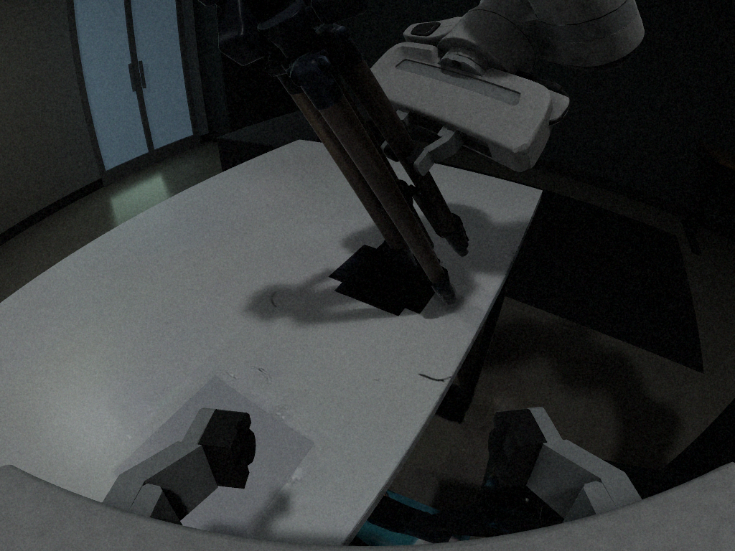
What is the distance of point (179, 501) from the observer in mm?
76

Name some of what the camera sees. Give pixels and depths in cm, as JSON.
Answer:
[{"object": "tripod", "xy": [322, 52], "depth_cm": 18.8}]

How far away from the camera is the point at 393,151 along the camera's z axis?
0.308 metres

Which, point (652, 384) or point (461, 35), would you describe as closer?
point (461, 35)

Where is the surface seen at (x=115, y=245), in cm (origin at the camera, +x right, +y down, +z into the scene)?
(-52.4, -6.2, 65.1)

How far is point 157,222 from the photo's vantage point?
2.376 ft

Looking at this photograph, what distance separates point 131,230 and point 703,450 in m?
1.268

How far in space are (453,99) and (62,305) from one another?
0.675m

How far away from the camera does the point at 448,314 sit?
0.488 metres

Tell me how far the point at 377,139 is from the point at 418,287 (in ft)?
4.378

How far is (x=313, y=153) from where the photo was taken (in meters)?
1.039

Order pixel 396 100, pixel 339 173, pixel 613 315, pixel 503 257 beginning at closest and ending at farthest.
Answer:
pixel 396 100 < pixel 503 257 < pixel 339 173 < pixel 613 315

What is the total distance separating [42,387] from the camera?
0.359 metres

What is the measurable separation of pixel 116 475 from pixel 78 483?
0.174ft

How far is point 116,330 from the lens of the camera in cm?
45.7

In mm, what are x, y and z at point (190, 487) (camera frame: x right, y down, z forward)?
(-47, 56, 80)

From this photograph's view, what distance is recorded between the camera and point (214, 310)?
49.7 cm

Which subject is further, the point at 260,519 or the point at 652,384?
the point at 652,384
